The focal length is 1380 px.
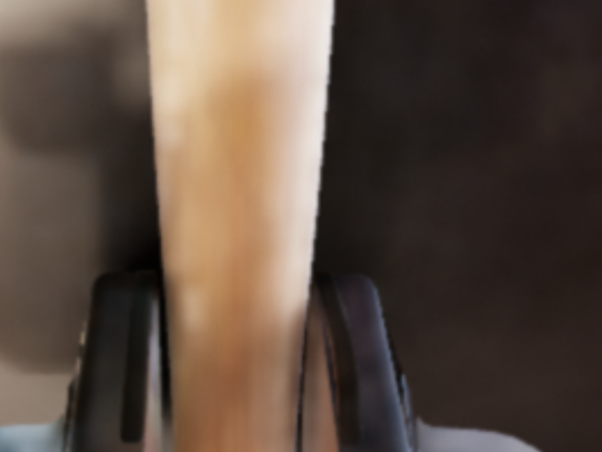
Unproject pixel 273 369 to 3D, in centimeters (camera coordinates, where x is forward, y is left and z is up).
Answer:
(13.8, 0.3, -1.4)

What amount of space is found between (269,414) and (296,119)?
0.03 m

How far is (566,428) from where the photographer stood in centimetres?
15.6

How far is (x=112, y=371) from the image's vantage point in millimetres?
122

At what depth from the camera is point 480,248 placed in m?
0.15

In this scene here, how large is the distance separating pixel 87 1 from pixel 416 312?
0.158ft

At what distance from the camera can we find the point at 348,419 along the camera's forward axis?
11.6 cm

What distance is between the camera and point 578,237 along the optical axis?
146 mm

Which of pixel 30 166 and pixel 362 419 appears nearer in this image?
pixel 362 419

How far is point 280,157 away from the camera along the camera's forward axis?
0.13 metres

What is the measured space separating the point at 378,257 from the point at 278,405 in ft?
0.06

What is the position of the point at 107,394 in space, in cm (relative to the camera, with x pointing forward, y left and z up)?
(11.8, 1.7, -1.5)

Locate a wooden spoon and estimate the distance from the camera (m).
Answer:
(237, 98), 0.128 m

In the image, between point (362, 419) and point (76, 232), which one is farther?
point (76, 232)

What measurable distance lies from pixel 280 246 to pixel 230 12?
0.02 m

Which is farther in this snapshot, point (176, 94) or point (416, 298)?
point (416, 298)

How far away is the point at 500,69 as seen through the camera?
0.451 ft

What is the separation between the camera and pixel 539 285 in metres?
0.15
